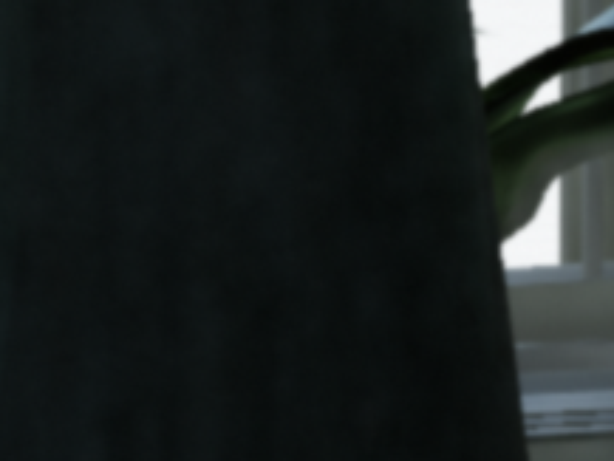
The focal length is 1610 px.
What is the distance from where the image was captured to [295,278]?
11.3 cm

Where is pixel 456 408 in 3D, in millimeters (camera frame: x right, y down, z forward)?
(12, 14, 124)

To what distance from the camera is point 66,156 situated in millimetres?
110

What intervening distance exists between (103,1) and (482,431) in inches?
1.80

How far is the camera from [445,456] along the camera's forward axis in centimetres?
12.2

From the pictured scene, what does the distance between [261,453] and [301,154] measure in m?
0.021

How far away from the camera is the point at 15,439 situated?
10.9 centimetres

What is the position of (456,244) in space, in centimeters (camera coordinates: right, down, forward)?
(1.2, 0.1, 12.8)

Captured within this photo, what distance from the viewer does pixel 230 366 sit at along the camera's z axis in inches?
4.34

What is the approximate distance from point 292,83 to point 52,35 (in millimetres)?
17

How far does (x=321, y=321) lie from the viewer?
11.4cm

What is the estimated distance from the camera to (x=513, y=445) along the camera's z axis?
0.444 feet

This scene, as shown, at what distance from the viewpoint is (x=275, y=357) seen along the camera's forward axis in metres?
0.112

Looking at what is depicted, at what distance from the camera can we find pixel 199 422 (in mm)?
110

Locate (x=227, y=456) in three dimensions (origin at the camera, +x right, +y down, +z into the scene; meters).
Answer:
(-0.005, 0.016, 0.110)
